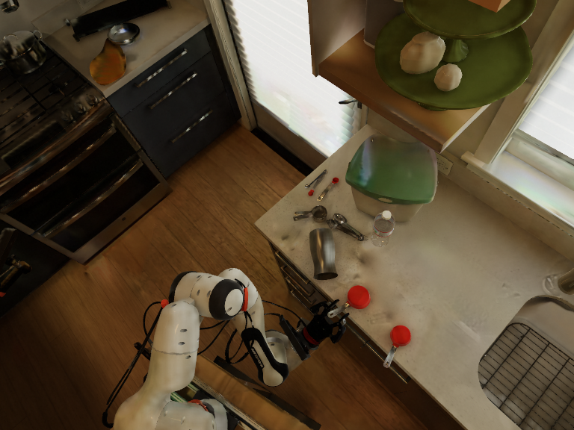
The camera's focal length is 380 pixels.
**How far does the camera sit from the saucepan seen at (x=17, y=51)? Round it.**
Around 1.8 m

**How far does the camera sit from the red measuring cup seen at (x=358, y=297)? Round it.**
Around 1.2 m

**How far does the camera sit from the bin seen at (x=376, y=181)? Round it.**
Around 1.2 m

